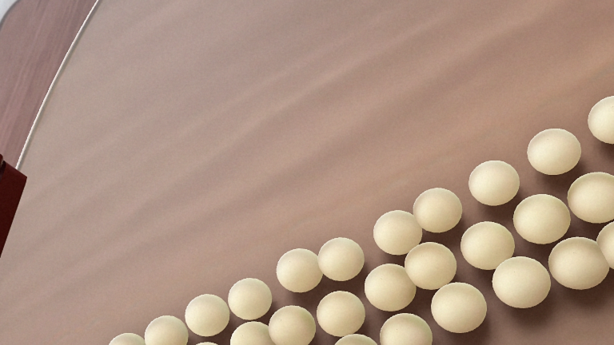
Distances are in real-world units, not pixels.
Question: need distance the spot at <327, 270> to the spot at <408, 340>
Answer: Roughly 0.035 m.

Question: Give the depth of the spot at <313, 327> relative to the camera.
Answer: It's roughly 0.215 m from the lens.

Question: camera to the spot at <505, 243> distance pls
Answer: Roughly 0.196 m from the viewpoint.

